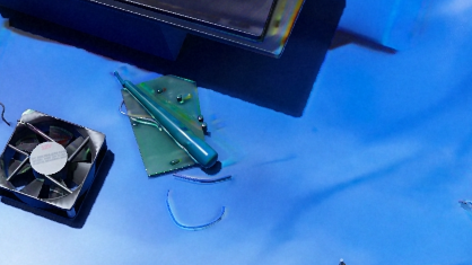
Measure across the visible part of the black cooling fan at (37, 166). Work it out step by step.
True size ≈ 8.3 cm
Endpoints: (25, 205), (54, 117)
Apparent size = √((54 − 25)² + (205 − 117)²) = 93 px
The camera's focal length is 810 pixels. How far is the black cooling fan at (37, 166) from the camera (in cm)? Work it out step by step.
Depth = focal length × true size / apparent size = 810 × 8.3 / 93 = 72.3 cm
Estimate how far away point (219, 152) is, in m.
0.737
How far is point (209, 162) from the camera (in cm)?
71.6
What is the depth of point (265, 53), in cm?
70.0
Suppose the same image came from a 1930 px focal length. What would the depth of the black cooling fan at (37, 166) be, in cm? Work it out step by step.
Depth = focal length × true size / apparent size = 1930 × 8.3 / 93 = 172.2 cm
